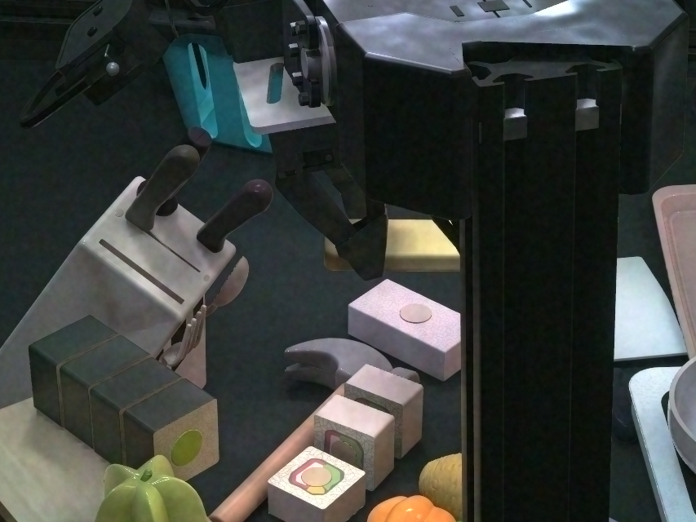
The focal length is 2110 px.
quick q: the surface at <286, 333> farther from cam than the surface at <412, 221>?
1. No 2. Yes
2

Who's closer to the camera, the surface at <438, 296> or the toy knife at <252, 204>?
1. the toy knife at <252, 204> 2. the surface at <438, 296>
1

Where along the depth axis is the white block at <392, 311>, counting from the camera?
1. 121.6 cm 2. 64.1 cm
1

